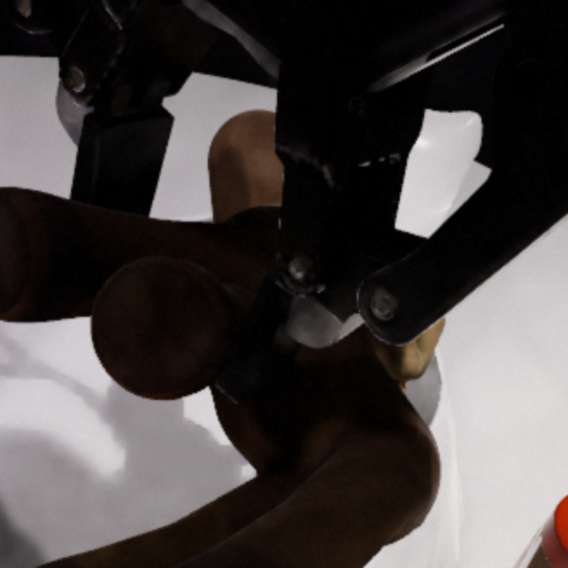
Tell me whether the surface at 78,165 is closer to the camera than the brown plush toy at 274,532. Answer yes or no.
No.

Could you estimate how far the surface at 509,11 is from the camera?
About 11.3 centimetres.

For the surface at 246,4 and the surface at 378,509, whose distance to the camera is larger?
The surface at 378,509.

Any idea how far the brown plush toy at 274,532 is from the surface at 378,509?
About 3.2 centimetres.

